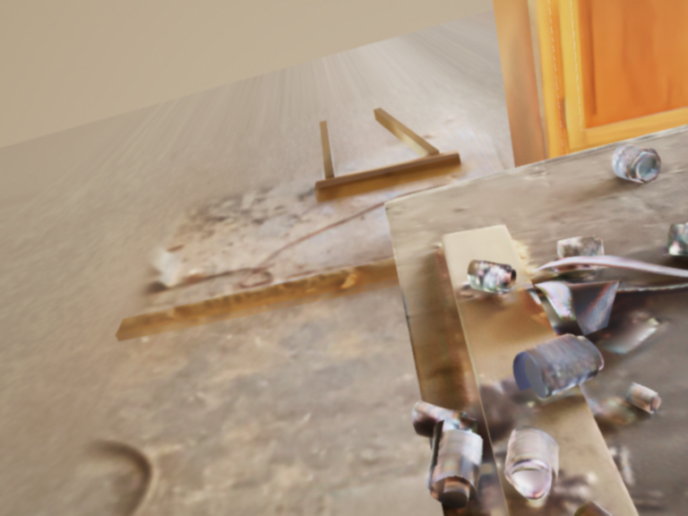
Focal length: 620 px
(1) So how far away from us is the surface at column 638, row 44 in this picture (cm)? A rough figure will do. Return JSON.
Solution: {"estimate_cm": 141}
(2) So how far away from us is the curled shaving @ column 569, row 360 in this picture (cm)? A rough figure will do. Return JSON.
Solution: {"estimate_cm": 27}
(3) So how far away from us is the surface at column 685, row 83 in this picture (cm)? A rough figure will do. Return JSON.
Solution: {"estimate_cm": 144}
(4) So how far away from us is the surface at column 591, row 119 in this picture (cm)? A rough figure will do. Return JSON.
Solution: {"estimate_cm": 149}
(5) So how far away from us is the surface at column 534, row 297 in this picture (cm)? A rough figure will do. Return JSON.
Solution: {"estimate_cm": 35}
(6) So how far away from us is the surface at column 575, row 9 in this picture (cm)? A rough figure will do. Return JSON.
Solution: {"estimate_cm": 138}
